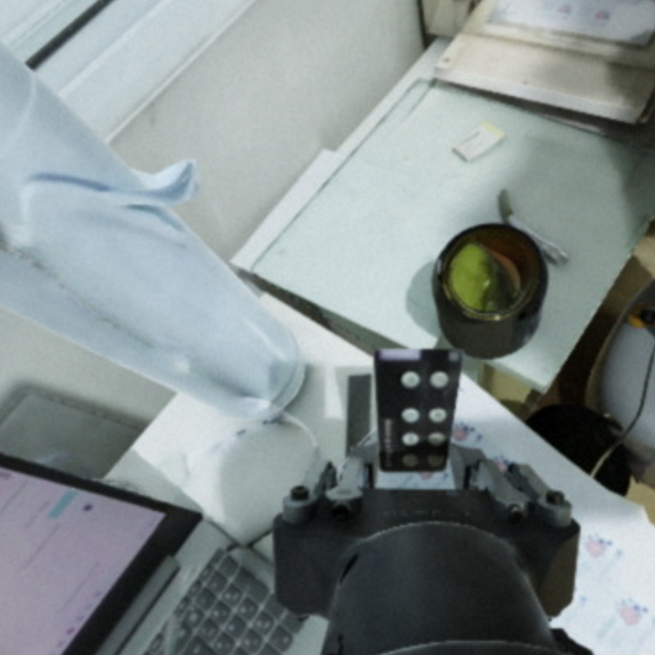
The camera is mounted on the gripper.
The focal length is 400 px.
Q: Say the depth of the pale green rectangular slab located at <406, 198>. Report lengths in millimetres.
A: 528 millimetres.
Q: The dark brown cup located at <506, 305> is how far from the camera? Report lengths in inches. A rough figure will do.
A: 12 inches.
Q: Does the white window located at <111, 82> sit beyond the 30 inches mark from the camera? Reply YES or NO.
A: NO.
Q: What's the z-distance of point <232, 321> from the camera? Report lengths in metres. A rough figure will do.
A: 0.34 metres.
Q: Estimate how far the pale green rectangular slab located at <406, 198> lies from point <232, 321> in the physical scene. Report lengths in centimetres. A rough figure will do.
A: 30 centimetres.
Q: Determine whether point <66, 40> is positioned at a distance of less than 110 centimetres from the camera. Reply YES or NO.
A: YES.
